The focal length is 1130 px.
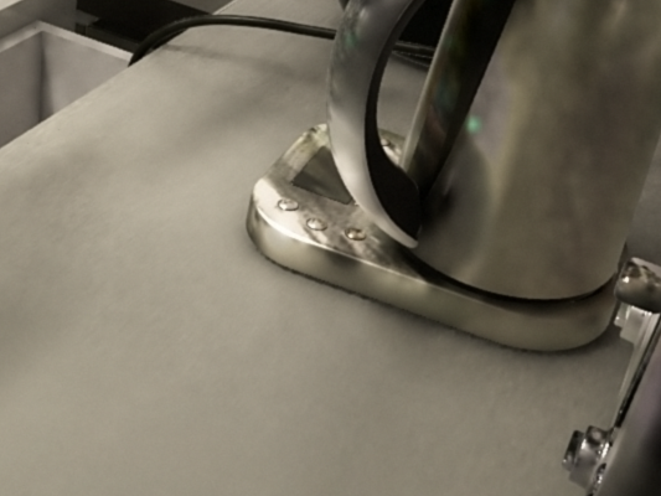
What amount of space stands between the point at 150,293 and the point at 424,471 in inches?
7.35

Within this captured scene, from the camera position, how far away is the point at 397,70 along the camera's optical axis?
0.942m

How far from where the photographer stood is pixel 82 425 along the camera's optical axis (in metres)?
0.539

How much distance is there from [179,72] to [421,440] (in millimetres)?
410

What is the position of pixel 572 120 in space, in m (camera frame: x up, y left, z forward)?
(0.066, -0.125, 0.588)

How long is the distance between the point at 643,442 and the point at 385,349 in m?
0.235

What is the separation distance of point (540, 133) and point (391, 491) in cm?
20.1

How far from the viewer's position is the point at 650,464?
410 mm

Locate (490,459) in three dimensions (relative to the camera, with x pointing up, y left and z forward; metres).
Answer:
(-0.106, -0.080, 0.572)

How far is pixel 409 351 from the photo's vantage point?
0.633m

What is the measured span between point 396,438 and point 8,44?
2.033 feet

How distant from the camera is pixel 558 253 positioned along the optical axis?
63.0 centimetres

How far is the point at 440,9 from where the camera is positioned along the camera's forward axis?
902 millimetres

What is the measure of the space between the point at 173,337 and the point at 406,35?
0.419 m

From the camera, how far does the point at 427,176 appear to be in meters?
0.641

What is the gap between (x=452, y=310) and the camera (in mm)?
649

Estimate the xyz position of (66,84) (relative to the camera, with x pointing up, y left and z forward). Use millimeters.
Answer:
(157, 254, 1070)

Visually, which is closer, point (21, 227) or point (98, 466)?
point (98, 466)

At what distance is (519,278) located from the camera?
636 mm

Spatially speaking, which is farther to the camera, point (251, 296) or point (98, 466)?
point (251, 296)
